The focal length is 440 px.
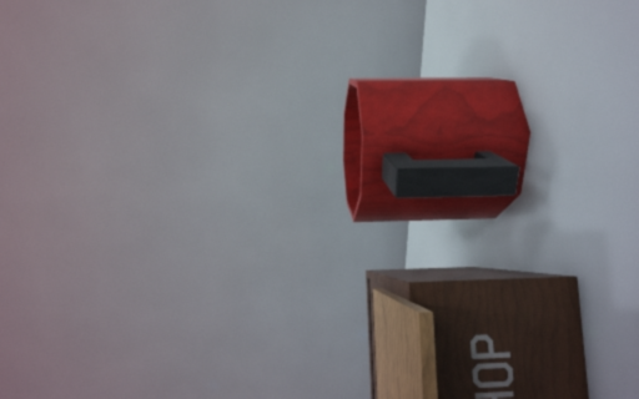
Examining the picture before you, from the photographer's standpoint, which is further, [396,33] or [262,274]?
[262,274]

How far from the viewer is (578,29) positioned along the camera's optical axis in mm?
210

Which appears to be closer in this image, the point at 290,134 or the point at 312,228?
the point at 290,134

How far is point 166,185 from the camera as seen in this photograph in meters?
0.495

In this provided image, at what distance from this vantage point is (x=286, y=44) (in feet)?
1.477

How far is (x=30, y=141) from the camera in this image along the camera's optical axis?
468mm

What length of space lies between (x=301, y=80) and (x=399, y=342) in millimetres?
330

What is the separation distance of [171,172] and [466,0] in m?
0.342

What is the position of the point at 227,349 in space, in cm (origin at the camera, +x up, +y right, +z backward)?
(-20.1, -12.2, -58.1)

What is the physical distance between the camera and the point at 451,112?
25.5 centimetres

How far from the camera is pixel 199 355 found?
582 millimetres

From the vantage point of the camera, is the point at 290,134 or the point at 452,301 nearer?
the point at 452,301

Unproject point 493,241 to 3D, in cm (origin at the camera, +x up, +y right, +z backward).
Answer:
(-2.9, 12.1, -30.4)

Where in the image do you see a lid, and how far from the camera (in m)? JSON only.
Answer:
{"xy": [397, 337], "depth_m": 0.207}

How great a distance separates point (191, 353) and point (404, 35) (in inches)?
18.65

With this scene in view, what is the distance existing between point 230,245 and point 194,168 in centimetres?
10.2

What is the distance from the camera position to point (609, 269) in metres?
0.192

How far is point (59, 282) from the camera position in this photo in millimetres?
530

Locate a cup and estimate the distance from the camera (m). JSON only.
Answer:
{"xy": [426, 175], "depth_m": 0.220}
